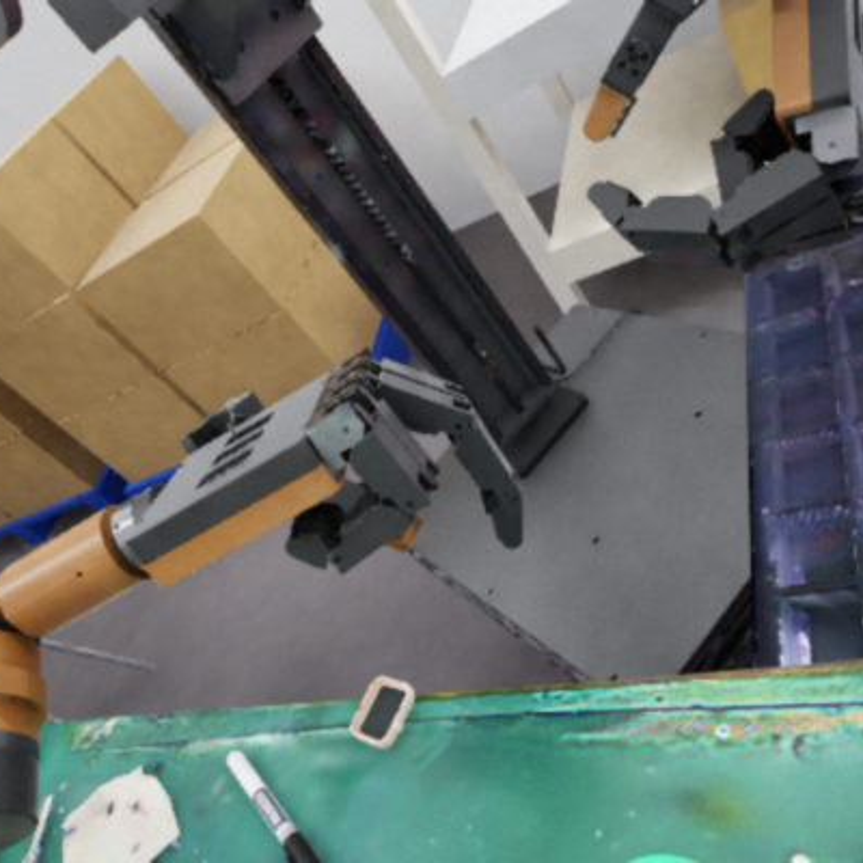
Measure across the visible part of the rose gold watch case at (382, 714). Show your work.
True size ≈ 4.5 cm
Edges: (368, 743), (398, 682)
Size in the image = √((398 − 368)² + (743 − 682)²) = 68 px
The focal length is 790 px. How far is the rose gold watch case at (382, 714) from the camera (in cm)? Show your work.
Distance from the camera = focal length × true size / size in the image = 790 × 4.5 / 68 = 52.3 cm
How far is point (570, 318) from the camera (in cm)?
141.7
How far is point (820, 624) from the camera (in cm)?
58.2
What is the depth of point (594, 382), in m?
1.261
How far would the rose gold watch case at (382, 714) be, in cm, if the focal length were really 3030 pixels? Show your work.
Distance from the camera = focal length × true size / size in the image = 3030 × 4.5 / 68 = 200.5 cm
